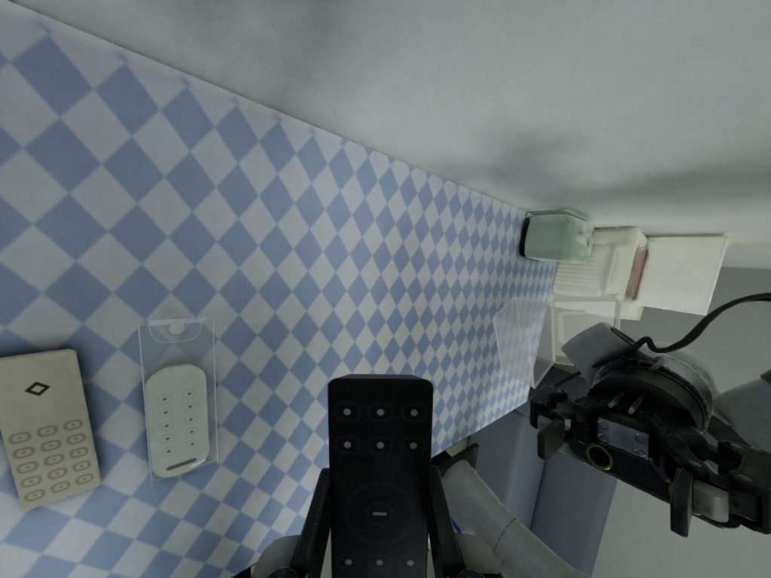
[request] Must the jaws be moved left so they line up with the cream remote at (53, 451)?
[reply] Yes
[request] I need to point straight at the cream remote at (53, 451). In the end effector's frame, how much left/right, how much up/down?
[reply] Left 0.284m; down 0.055m
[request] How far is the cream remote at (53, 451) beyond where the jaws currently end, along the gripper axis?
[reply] 0.076m
